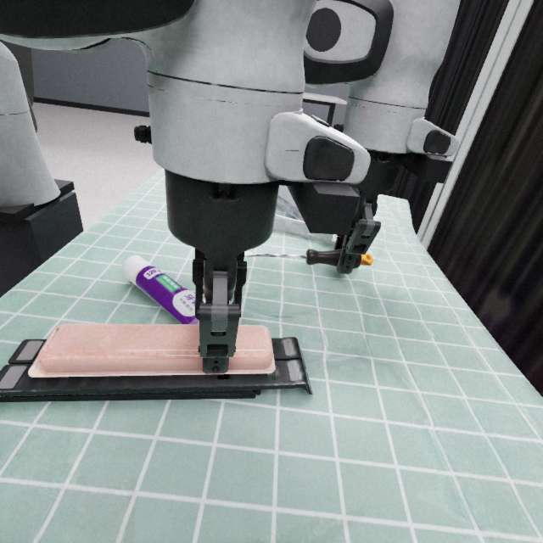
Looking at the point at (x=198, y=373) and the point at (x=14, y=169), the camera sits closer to the point at (x=198, y=373).
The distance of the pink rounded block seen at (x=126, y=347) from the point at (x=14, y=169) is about 0.44m.
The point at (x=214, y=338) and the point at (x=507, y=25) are 0.86m apart.
